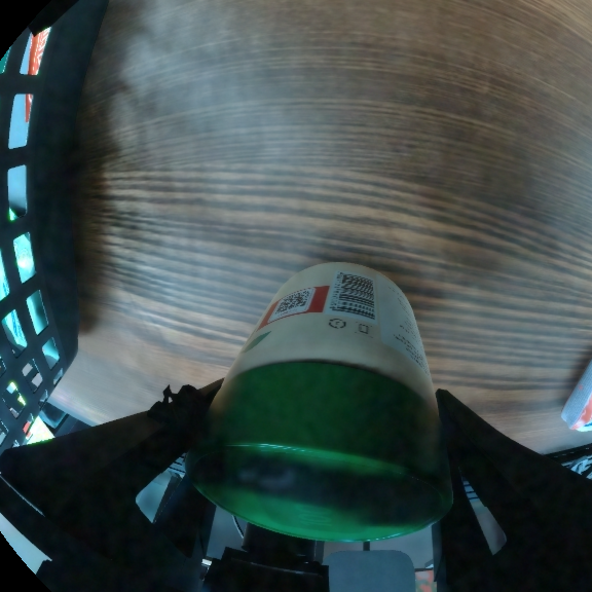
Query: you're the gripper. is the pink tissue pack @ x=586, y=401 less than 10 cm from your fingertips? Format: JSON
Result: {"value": false}
